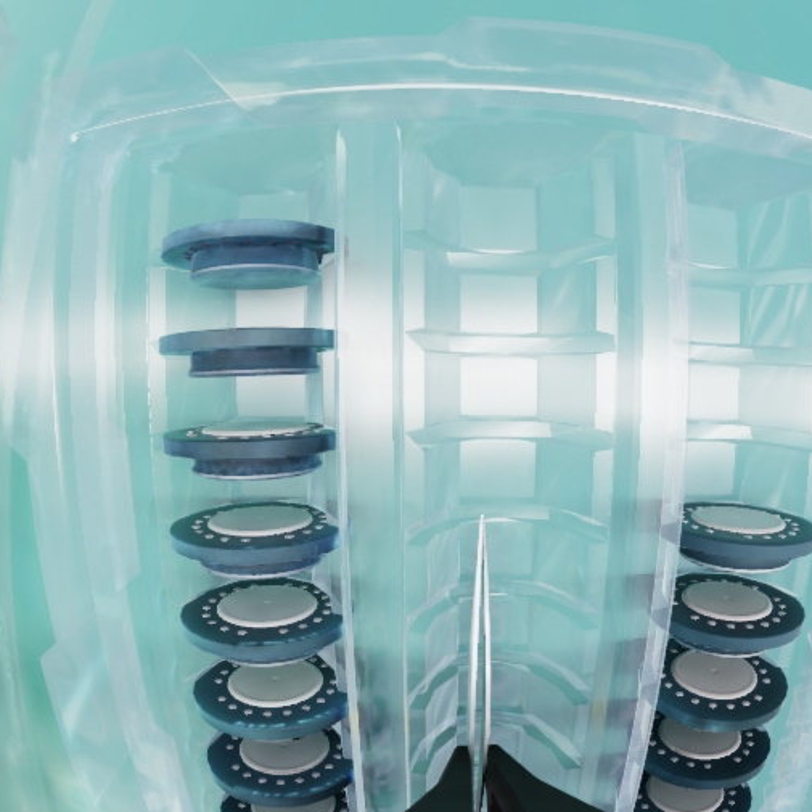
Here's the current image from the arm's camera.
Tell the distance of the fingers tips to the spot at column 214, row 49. About 8.3 in.
